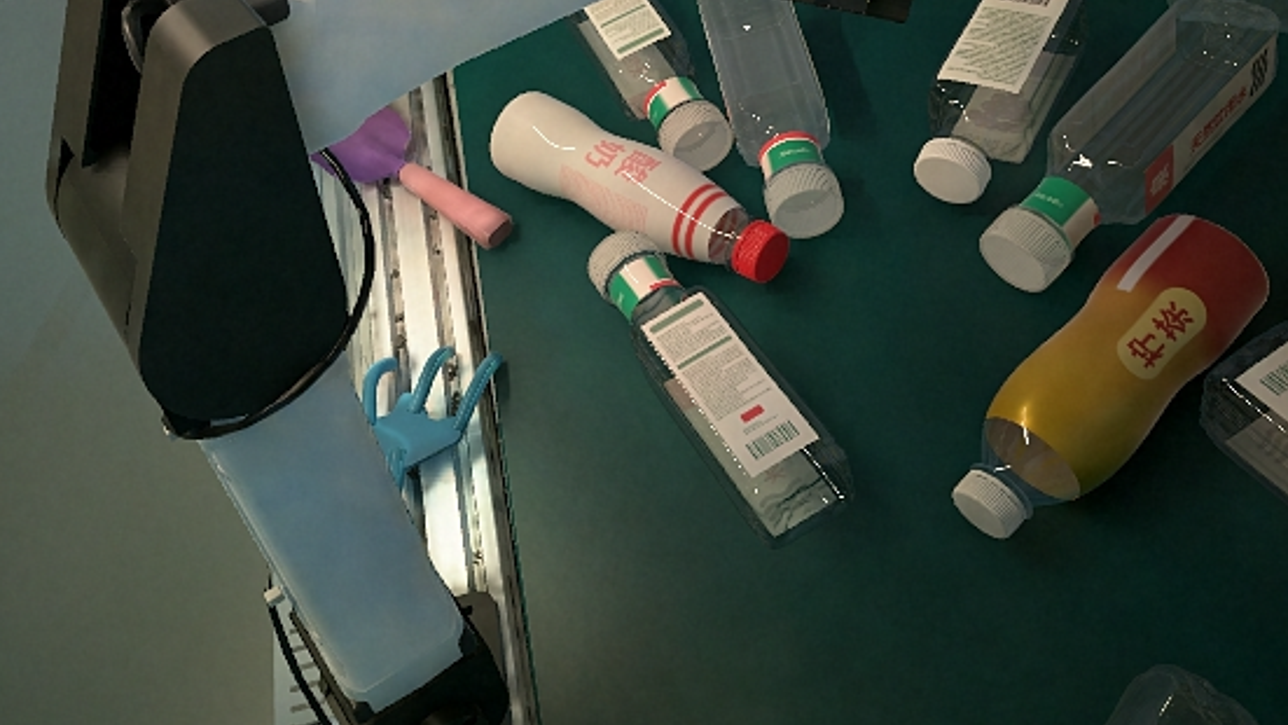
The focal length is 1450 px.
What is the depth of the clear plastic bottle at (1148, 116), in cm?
76.5
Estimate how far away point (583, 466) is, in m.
0.793
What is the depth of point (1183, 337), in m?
0.674
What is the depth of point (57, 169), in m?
0.447
